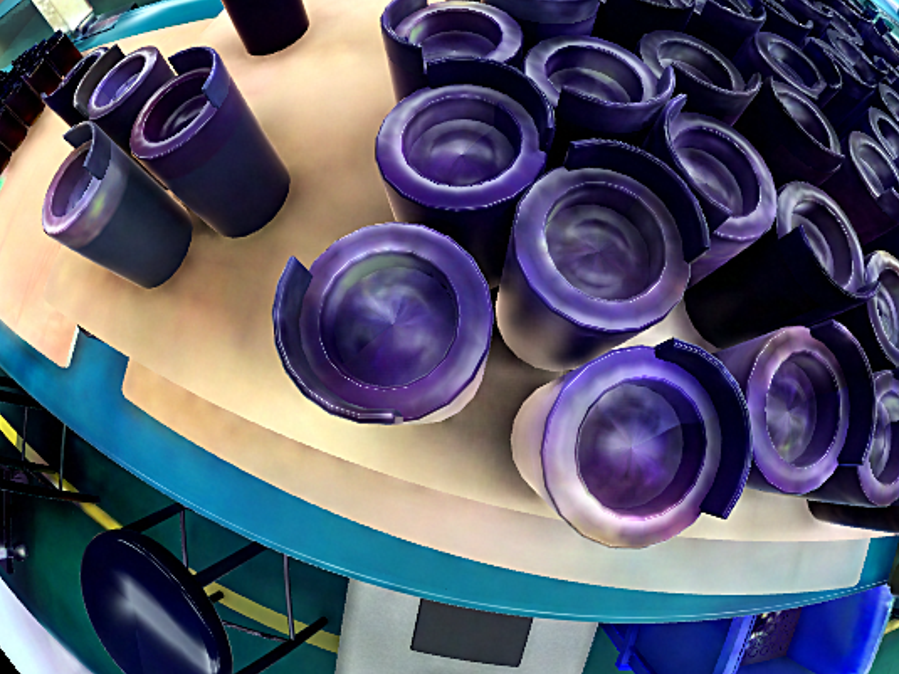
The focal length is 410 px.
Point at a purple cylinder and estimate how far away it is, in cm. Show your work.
Location: (641, 246)
Opposite edges: (521, 197), (660, 321)
Size in the image = √((660 − 521)² + (321 − 197)²) = 186 px
Actual size ≈ 2.9 cm
Depth = focal length × actual size / size in the image = 410 × 2.9 / 186 = 6.4 cm
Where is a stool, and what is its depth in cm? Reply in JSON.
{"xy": [172, 616], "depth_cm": 32.2}
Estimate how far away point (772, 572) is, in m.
0.13
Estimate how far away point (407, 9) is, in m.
0.07
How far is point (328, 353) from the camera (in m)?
0.06
